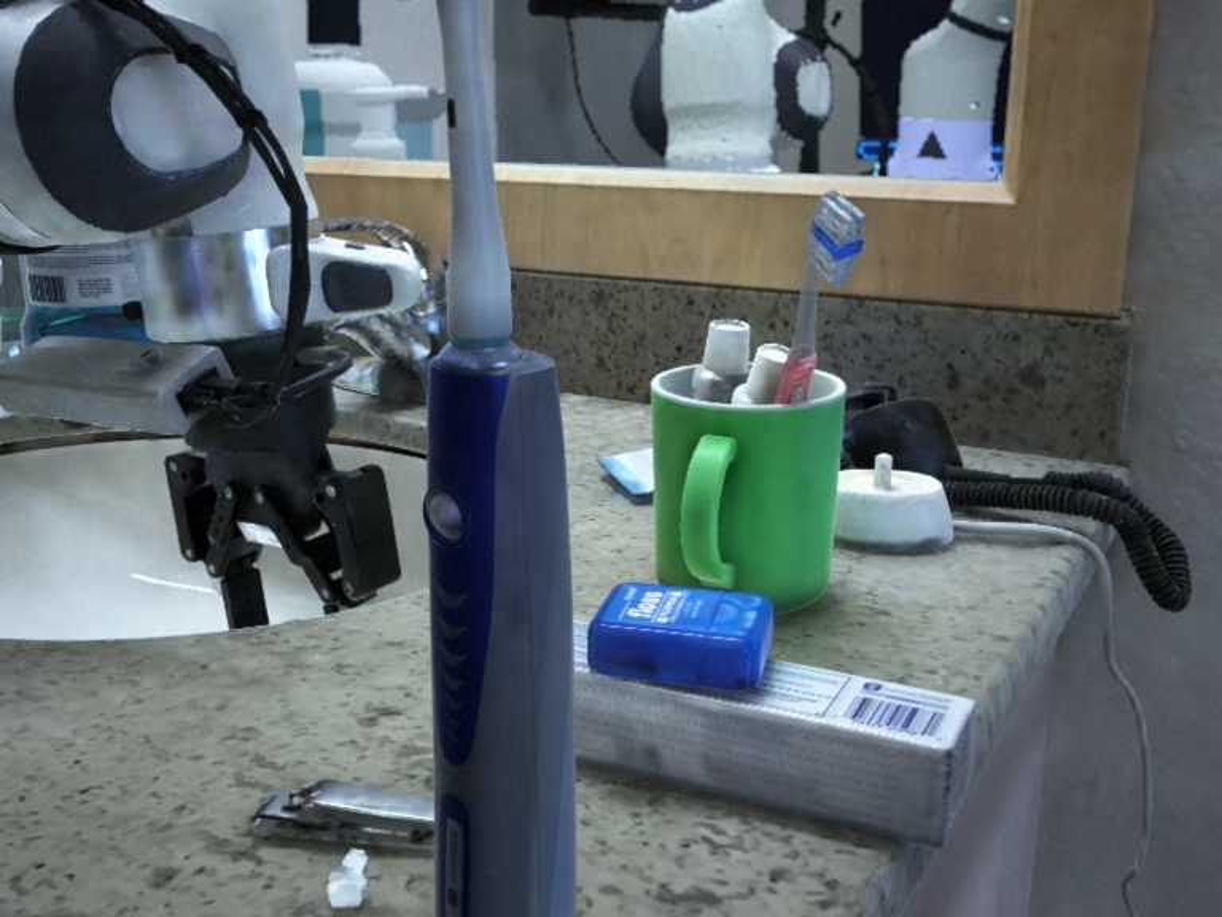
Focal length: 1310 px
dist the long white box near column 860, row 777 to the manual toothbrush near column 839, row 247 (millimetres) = 165
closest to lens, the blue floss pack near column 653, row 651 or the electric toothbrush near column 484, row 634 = electric toothbrush
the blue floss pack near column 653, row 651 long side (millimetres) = 54
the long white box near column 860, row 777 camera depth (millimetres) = 363
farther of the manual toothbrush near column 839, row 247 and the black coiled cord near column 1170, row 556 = black coiled cord
